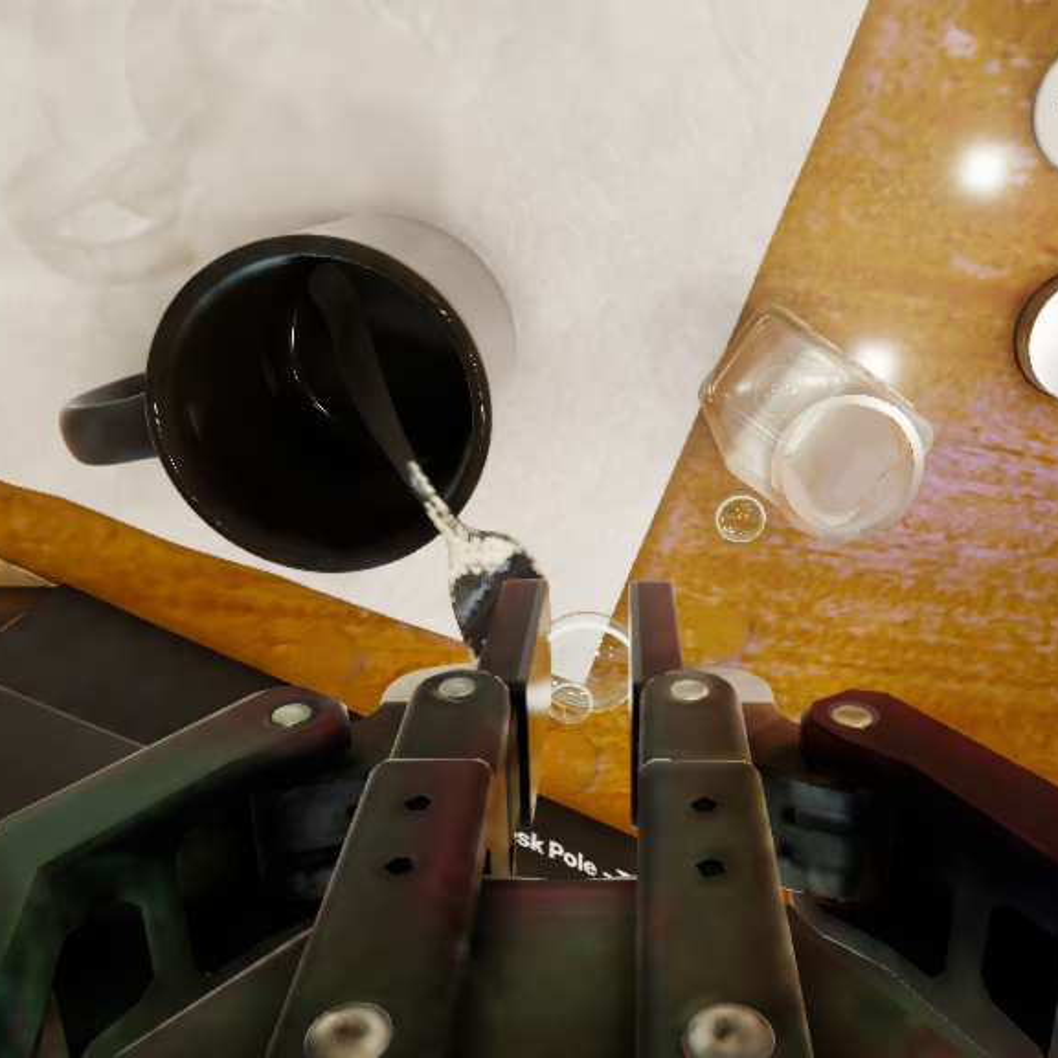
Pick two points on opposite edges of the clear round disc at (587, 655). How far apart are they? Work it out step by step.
Physical size ≈ 1.7 cm
Opposite edges: (587, 612), (587, 710)
Size in pixels = 710 - 612 = 98 px
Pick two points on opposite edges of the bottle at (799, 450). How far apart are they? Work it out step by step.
Physical size ≈ 4.2 cm
Opposite edges: (764, 496), (864, 367)
Size in pixels = √((864 - 764)² + (496 - 367)²) = 163 px
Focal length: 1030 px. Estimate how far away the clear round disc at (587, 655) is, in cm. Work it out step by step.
Distance = focal length × physical size / size in pixels = 1030 × 1.7 / 98 = 17.9 cm
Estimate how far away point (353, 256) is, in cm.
23.5
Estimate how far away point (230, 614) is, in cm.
37.1
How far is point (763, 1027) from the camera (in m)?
0.069
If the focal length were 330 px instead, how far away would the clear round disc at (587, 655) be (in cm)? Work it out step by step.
Distance = focal length × physical size / size in pixels = 330 × 1.7 / 98 = 5.7 cm
